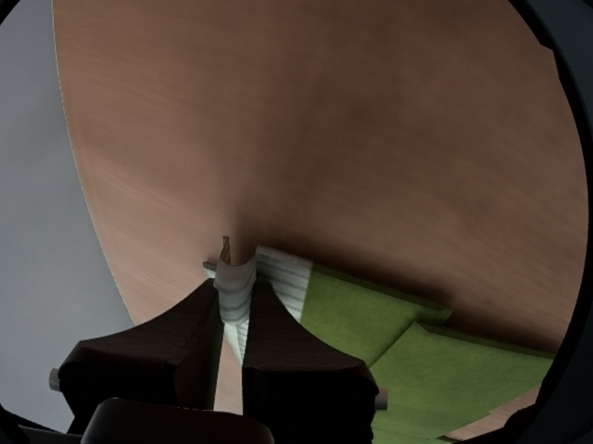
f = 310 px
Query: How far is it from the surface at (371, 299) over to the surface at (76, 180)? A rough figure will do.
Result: Approximately 16 centimeters.
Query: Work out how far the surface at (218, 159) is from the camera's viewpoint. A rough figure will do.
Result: The depth is 10 centimeters.
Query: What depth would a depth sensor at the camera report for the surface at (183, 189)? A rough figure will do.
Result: It's roughly 11 centimeters from the lens.
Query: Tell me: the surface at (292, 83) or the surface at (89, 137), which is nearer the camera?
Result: It's the surface at (292, 83).
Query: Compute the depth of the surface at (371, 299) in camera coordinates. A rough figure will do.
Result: The camera is 10 centimeters from the surface at (371, 299).
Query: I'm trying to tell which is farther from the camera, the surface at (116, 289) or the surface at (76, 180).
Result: The surface at (116, 289) sits farther back.
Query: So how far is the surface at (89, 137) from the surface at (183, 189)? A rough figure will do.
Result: Around 6 centimeters.
